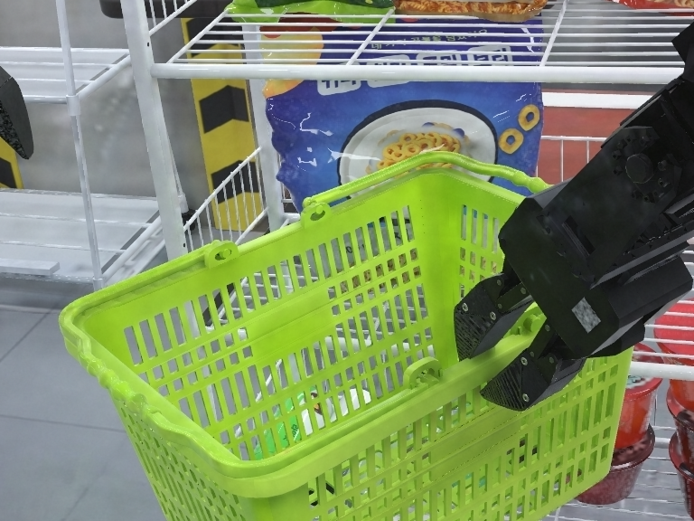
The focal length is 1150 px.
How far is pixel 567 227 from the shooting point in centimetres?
53.0

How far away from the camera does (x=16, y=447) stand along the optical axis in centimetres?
205.9

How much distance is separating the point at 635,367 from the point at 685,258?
1.486 m

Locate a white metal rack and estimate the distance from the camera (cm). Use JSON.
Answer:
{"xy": [89, 235], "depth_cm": 233.5}

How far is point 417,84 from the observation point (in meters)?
1.088

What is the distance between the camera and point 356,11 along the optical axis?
1.092m

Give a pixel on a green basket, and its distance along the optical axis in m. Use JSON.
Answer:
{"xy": [566, 436], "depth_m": 0.793}

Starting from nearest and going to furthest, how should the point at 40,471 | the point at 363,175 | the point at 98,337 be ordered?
the point at 98,337 → the point at 363,175 → the point at 40,471

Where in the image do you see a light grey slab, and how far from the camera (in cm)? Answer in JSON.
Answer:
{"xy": [8, 267], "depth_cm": 243.4}

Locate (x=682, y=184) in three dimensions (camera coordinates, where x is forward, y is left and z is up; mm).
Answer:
(458, -134, 30)

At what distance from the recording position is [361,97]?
3.586 ft

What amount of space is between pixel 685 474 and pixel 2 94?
0.770 m

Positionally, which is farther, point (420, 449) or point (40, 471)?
point (40, 471)

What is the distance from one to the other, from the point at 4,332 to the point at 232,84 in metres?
0.725

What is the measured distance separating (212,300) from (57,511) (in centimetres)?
118.0

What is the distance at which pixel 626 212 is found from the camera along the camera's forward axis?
1.577ft

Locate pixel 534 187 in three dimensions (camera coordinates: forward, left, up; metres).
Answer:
(0.874, -0.142, 0.055)

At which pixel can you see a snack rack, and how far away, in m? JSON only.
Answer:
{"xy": [614, 75], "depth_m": 0.884}

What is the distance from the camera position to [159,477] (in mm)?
798

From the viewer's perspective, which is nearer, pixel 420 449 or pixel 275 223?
pixel 420 449

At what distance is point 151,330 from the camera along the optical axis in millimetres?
821
